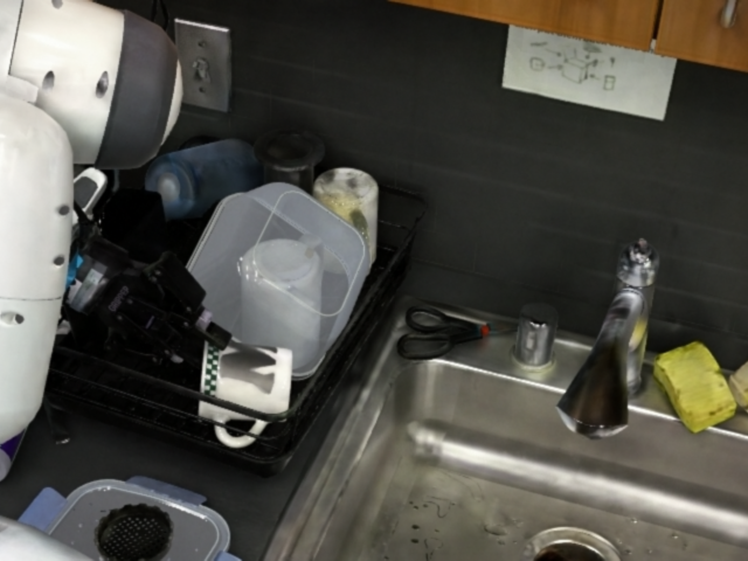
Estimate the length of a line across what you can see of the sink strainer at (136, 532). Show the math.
Physical size ≈ 7.3 cm
Edge pixels: (94, 532), (172, 532)
Size in pixels = 172 − 94 = 78 px
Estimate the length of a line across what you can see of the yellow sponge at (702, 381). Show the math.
Physical size ≈ 6.5 cm
Edge pixels: (668, 399), (722, 372)
Size in pixels = √((722 − 668)² + (399 − 372)²) = 60 px
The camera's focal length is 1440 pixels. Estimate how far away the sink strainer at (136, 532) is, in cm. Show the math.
Distance = focal length × physical size / size in pixels = 1440 × 7.3 / 78 = 134.8 cm
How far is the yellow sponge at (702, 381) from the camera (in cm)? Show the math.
Distance = focal length × physical size / size in pixels = 1440 × 6.5 / 60 = 156.0 cm
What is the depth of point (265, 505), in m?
1.427
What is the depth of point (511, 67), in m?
1.536
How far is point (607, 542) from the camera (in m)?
1.588
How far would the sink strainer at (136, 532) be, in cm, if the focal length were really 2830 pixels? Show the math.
Distance = focal length × physical size / size in pixels = 2830 × 7.3 / 78 = 264.9 cm
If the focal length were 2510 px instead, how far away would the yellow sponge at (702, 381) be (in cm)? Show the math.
Distance = focal length × physical size / size in pixels = 2510 × 6.5 / 60 = 271.9 cm
